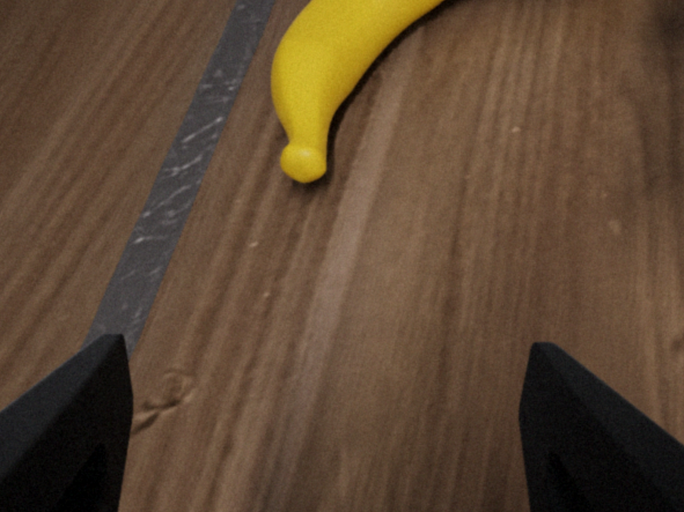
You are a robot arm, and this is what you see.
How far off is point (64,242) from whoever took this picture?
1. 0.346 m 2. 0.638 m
1
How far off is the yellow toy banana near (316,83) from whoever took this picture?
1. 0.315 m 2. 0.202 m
1
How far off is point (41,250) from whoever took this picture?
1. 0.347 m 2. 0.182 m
1
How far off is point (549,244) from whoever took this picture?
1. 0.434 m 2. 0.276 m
2
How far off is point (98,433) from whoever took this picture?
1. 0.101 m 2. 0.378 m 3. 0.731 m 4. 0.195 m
1
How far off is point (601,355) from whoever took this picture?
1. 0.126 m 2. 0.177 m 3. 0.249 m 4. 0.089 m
3
